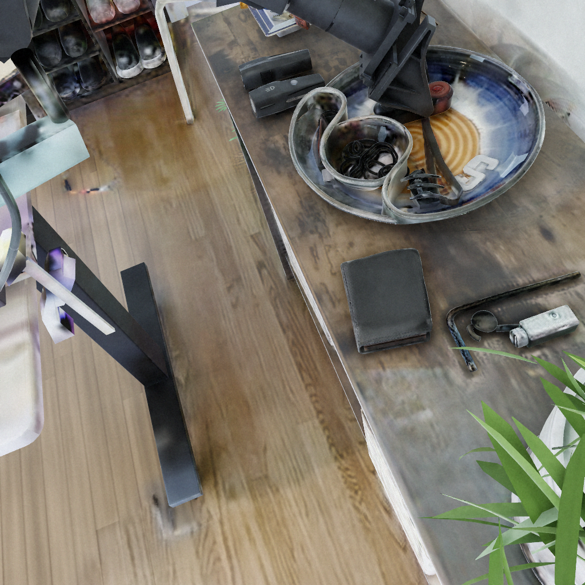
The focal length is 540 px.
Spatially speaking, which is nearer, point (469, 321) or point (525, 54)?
point (469, 321)

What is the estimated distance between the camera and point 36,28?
1.850 metres

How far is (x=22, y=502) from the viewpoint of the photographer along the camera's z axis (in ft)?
4.312

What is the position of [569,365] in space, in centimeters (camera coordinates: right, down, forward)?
(25.2, 6.7, 49.1)

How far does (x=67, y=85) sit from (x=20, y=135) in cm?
205.0

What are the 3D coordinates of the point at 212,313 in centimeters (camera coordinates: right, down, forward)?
(-22.2, 6.0, 150.1)

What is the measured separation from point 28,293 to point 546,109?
2.207 feet

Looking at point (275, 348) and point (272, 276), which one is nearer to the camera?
point (275, 348)

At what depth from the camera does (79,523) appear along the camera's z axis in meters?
1.262

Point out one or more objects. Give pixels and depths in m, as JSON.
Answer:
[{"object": "potted plant", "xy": [560, 511], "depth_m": 0.156}, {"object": "black shoe", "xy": [147, 45], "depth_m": 2.075}, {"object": "wallet", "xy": [385, 311], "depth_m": 0.526}, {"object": "black torch", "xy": [256, 75], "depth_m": 0.757}]

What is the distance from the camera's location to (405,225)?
60.6 centimetres

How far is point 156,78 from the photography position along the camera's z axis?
6.983ft

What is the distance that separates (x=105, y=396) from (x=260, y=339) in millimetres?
434

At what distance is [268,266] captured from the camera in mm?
1551

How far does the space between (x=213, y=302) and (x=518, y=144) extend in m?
1.050

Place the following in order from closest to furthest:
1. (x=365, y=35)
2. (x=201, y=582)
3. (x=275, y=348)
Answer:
(x=365, y=35)
(x=201, y=582)
(x=275, y=348)

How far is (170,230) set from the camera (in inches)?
66.65

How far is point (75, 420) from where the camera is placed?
4.611 ft
